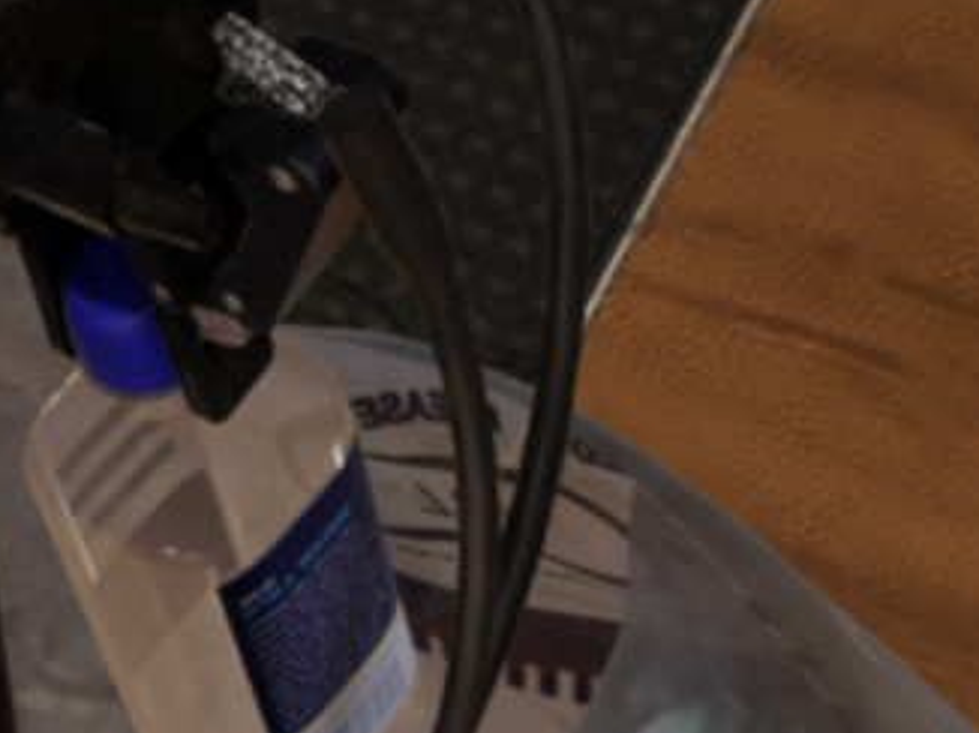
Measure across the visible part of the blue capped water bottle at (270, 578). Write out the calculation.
True span ≈ 7.0 cm
Endpoints: (93, 633), (385, 543)
Span in pixels = √((385 - 93)² + (633 - 543)²) = 306 px
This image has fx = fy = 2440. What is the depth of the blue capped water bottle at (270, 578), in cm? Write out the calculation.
Distance from the camera = focal length · true span / span in pixels = 2440 · 7.0 / 306 = 55.8 cm
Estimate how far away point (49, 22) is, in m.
0.31
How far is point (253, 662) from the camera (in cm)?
53.4
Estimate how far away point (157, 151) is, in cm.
43.8
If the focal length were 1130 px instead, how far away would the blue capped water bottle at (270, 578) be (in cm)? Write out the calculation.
Distance from the camera = focal length · true span / span in pixels = 1130 · 7.0 / 306 = 25.8 cm
